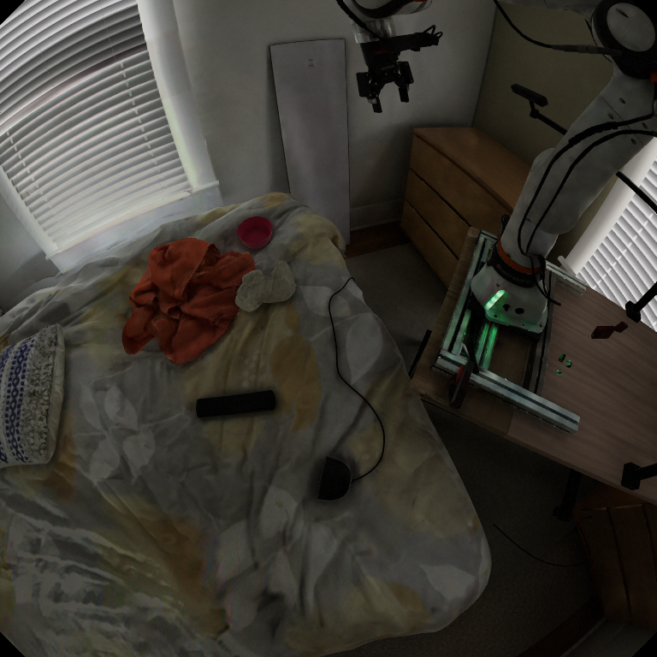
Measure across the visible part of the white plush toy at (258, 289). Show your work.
True span ≈ 17.5 cm
Edges: (235, 299), (293, 275)
Span in the image = √((293 − 235)² + (299 − 275)²) = 63 px
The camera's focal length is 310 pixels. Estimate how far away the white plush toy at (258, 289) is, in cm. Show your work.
Depth = focal length × true span ÷ span in the image = 310 × 17.5 ÷ 63 = 86.1 cm
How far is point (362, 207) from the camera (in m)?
1.910
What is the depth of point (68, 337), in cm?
81.6
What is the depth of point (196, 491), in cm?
60.9
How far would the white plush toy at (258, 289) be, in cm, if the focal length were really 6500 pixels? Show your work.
Depth = focal length × true span ÷ span in the image = 6500 × 17.5 ÷ 63 = 1805.6 cm
